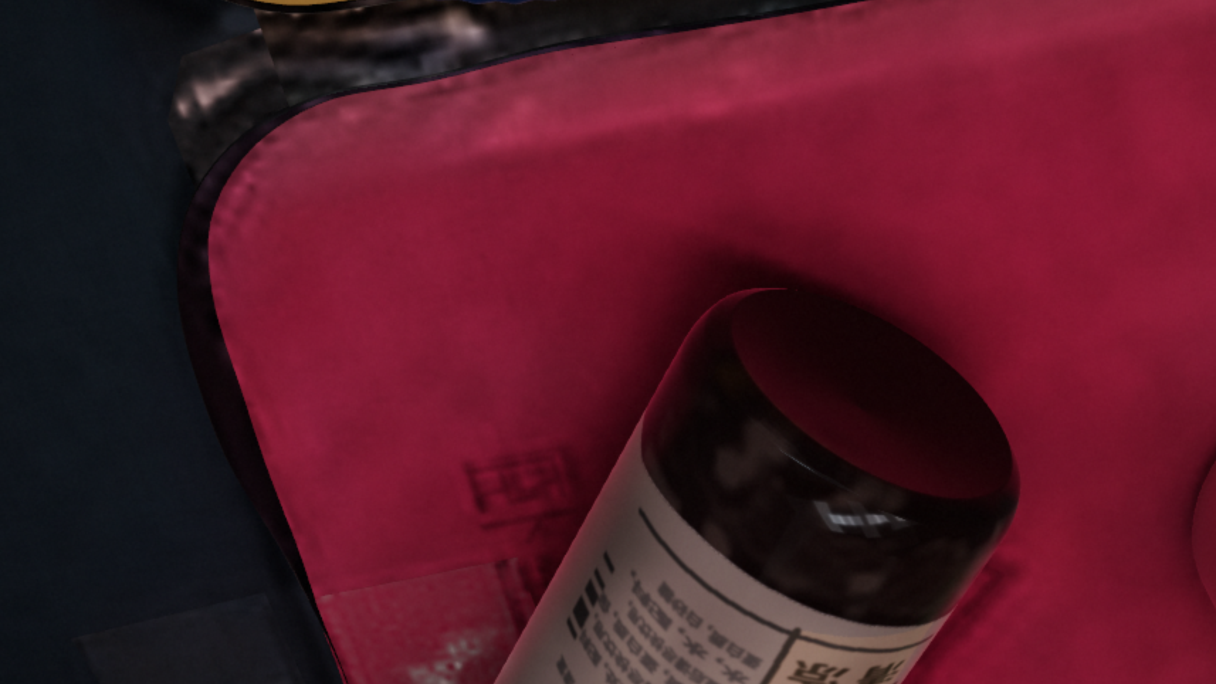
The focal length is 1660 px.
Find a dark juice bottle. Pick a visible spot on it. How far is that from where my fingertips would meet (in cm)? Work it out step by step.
Where the fingertips would meet: at (615, 565), depth ≈ 10.1 cm
Dark juice bottle: at (871, 486), depth ≈ 27.3 cm
Ahead = object depth - fingertip depth = 27.3 - 10.1 = 17.2 cm
Right of the fingertips ≈ 3.1 cm
Down from the fingertips ≈ 2.7 cm
Distance = sqrt(ahead^2 + right^2 + down^2) = sqrt(17.2^2 + 3.1^2 + 2.7^2) = 17.7 cm
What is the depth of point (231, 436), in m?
0.345
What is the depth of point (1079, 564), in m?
0.360
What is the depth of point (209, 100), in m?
0.316
